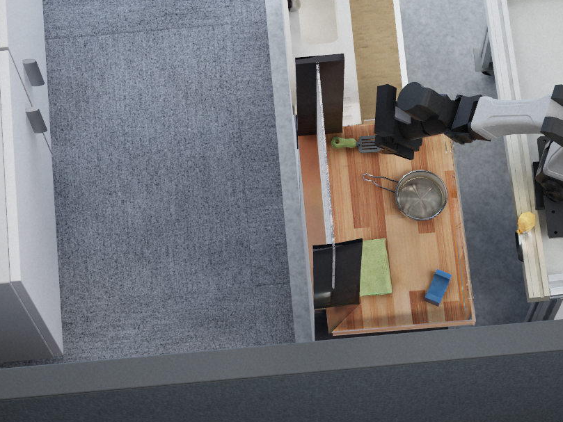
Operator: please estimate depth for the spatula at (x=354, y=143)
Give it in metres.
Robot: Approximately 4.11 meters.
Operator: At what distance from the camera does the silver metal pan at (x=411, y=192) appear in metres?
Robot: Depth: 4.10 meters.
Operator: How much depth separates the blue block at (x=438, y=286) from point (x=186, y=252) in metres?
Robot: About 0.62 meters further away.
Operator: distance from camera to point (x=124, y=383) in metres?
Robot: It's about 3.77 meters away.
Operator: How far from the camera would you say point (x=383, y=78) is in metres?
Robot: The camera is 4.29 meters from point (x=383, y=78).
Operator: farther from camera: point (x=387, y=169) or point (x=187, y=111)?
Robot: Looks like point (x=187, y=111).
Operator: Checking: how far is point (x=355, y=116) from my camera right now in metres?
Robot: 4.14 meters, roughly.
